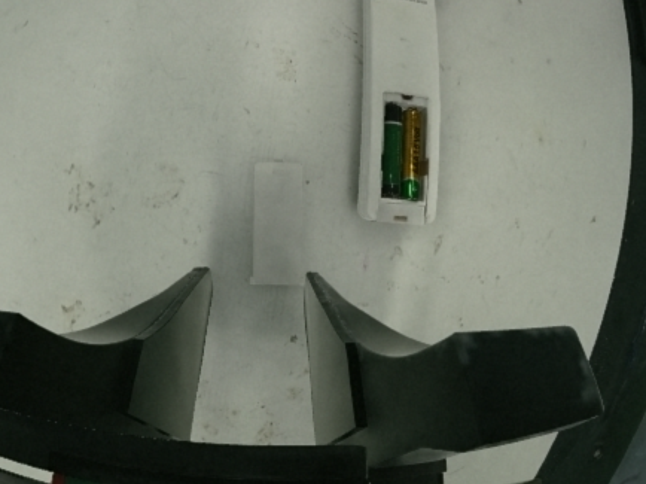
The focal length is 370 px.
<question>More than 0.5 inches wide: is that true of the battery cover near [282, 179]? Return a boolean.</question>
<answer>true</answer>
<question>the depth at the white remote control near [405, 64], in inches? Roughly is fine.</question>
<answer>6 inches</answer>
